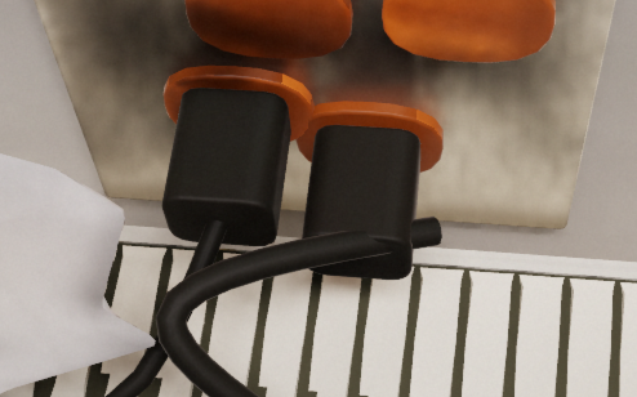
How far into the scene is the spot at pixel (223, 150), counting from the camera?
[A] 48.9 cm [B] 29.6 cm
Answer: [B]
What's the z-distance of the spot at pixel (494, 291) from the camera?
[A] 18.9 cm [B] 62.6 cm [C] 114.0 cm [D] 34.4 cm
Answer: [D]
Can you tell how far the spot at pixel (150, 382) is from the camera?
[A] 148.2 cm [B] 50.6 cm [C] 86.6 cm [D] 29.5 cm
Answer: [D]
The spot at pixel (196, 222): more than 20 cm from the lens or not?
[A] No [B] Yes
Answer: [B]
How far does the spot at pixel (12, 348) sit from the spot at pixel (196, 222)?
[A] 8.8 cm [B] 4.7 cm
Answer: [B]
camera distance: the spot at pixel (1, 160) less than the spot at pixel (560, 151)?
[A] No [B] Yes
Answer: [B]
